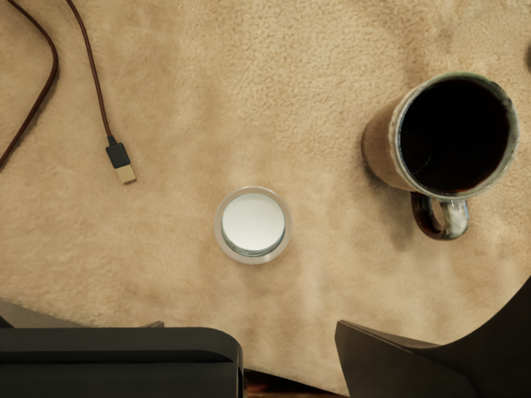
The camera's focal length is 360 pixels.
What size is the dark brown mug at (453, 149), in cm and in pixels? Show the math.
Real size ~ 7.5 cm
Edge pixels: (405, 92), (487, 189)
Size in the image = sqrt((487 - 405)**2 + (189 - 92)**2) = 127 px
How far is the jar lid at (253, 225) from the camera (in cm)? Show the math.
Real size ~ 4.3 cm
Edge pixels: (253, 192), (253, 256)
Size in the image = 256 - 192 = 64 px
Distance = focal length * real size / size in the image = 360 * 4.3 / 64 = 24.2 cm
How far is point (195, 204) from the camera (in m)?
0.291
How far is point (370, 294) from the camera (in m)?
0.303
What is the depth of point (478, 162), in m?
0.234
